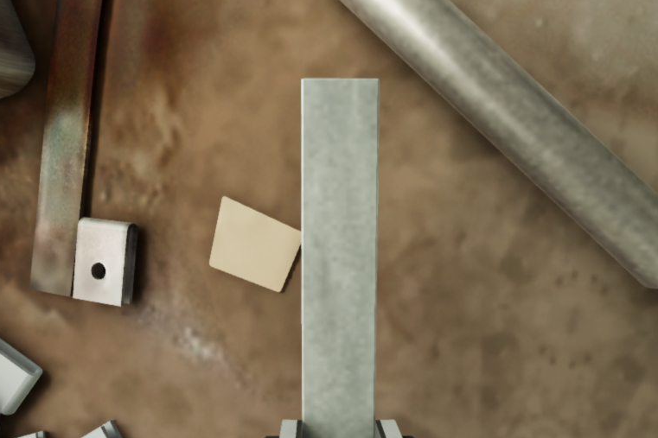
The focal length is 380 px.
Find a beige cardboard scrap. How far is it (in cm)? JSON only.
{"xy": [237, 236], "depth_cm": 18.6}
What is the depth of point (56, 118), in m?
0.200
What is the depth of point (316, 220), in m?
0.123
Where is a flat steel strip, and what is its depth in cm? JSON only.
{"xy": [61, 232], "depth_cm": 20.3}
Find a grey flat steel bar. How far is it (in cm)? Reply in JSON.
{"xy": [348, 363], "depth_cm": 12.7}
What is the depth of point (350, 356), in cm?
12.7
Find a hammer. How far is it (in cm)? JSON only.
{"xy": [656, 258], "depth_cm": 14.8}
